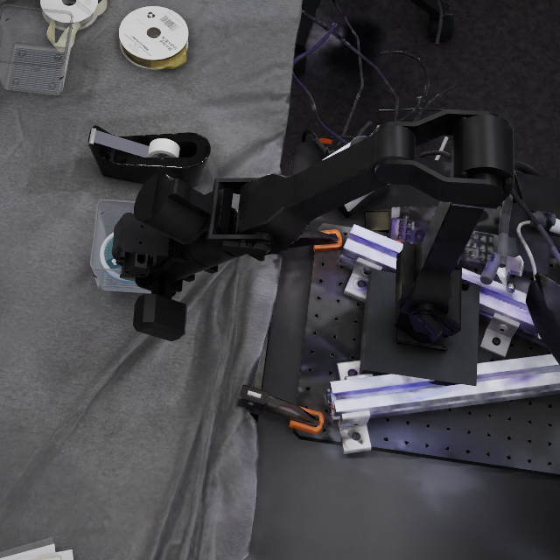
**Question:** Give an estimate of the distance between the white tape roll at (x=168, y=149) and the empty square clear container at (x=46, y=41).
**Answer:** 0.28 m

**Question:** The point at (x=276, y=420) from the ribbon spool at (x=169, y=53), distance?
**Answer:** 0.56 m

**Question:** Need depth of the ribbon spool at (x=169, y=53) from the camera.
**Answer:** 1.60 m

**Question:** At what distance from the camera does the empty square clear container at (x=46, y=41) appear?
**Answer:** 1.60 m

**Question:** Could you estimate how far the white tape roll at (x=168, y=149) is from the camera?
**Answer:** 1.48 m

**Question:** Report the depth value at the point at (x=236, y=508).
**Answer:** 1.32 m

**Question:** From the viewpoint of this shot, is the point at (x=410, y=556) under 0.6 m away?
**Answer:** no

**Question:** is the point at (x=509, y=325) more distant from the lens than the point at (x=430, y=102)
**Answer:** no

